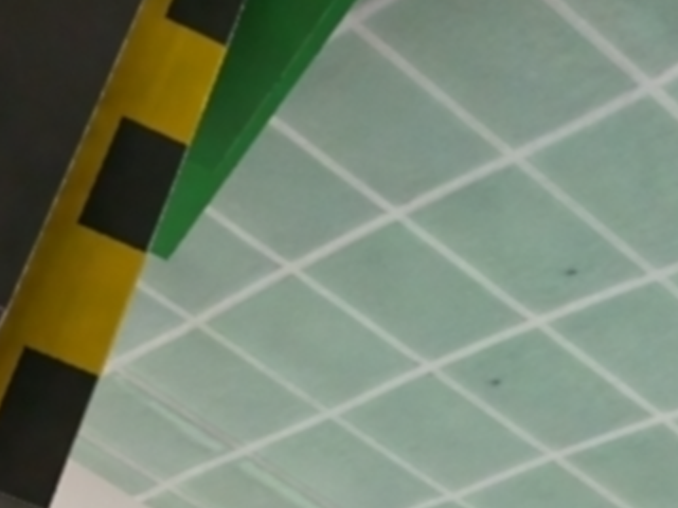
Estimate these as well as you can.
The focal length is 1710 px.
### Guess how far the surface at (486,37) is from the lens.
approx. 33.6 cm

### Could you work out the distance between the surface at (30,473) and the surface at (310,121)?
approx. 25.5 cm

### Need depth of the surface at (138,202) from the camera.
approx. 13.9 cm

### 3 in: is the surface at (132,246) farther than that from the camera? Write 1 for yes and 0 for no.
1

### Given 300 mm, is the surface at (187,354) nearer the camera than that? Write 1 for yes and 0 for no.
0

